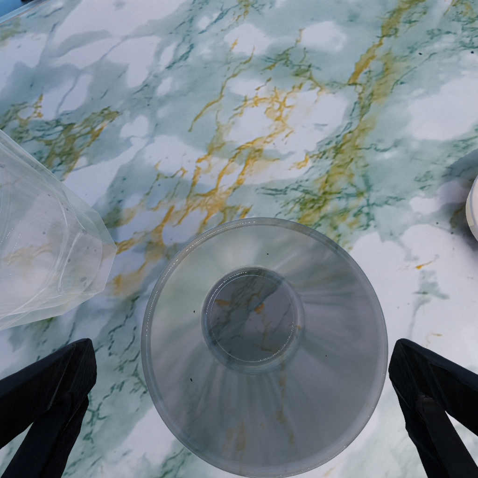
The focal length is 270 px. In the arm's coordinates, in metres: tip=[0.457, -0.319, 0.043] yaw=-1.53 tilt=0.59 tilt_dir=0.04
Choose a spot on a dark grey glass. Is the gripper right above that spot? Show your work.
Dark grey glass: at (304, 347)
Spot straight below the gripper: (242, 331)
Gap right in the image ~ 0.031 m
Gap up in the image ~ -0.006 m
Image right, in the arm's axes = (cos(yaw), sin(yaw)) = (cos(-1.53), sin(-1.53)) = (0.041, -0.999)
Image up, in the arm's axes = (-sin(yaw), cos(yaw)) = (0.999, 0.041)
Move = gap right * image right + gap up * image up = 0.031 * (0.041, -0.999) + (-0.006) * (0.999, 0.041) = (-0.005, -0.031) m
New position = tip + move = (0.457, -0.319) + (-0.005, -0.031) = (0.452, -0.350) m
Length of the move = sqrt((-0.005)**2 + (-0.031)**2) = 0.031 m
Lined up (within 0.02 m)? 0.031 >= 0.02, so no
